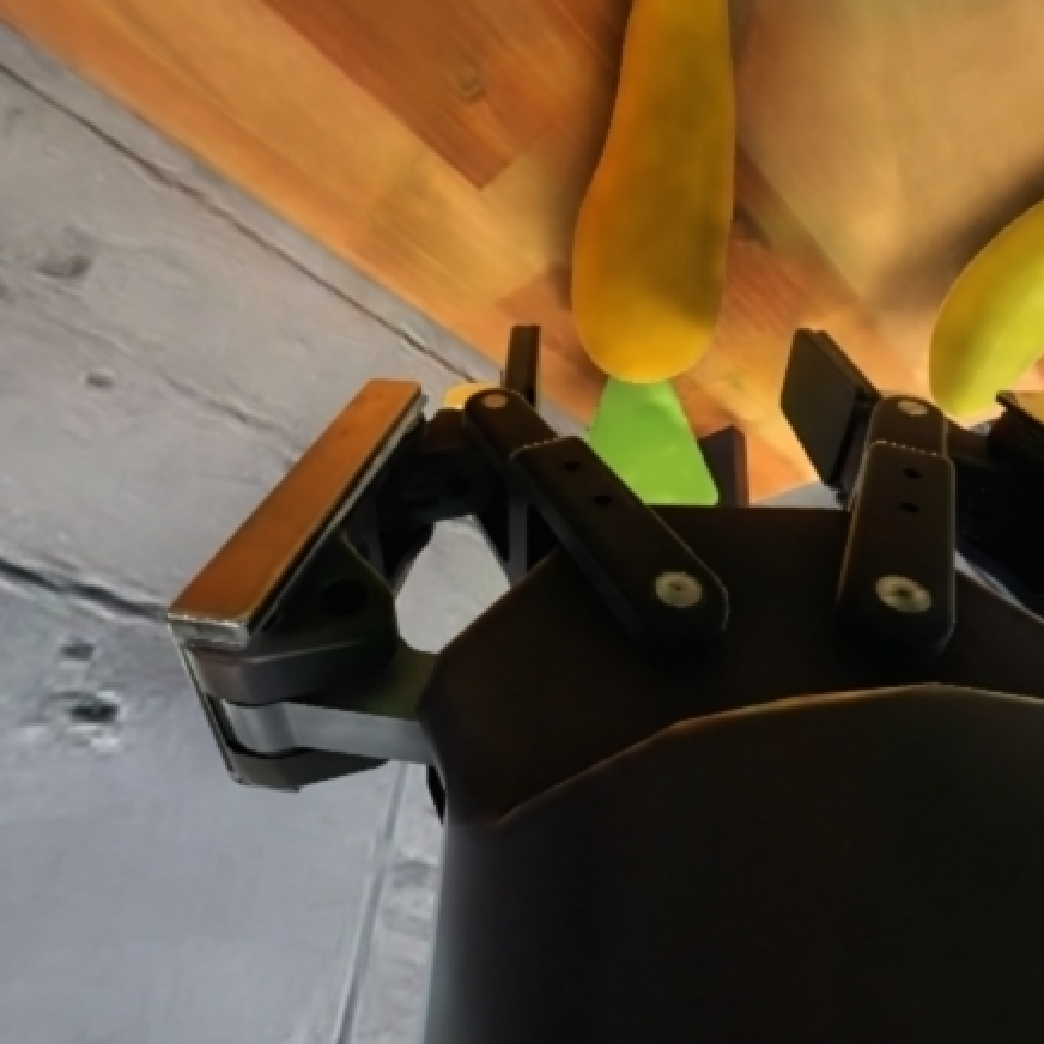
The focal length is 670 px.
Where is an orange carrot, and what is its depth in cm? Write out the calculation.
Position in the image: (621, 264)
Edges: (579, 213), (730, 220)
Apparent span = √((730 − 579)² + (220 − 213)²) = 151 px
Physical span ≈ 3.7 cm
Depth = focal length × physical span ÷ apparent span = 670 × 3.7 ÷ 151 = 16.4 cm
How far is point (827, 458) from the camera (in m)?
0.140
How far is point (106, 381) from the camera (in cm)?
14.7
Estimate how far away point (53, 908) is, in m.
0.113
